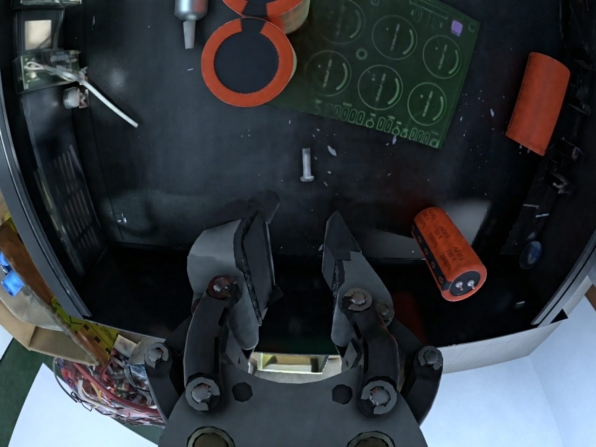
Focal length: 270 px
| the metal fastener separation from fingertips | 6.3 centimeters |
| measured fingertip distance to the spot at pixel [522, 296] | 25.5 centimeters |
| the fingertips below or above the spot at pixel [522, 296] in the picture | above |
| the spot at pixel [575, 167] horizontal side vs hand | right |
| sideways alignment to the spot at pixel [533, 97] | right 16.1 centimeters |
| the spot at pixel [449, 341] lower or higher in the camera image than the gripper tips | lower |
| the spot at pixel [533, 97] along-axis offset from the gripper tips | 5.5 centimeters |
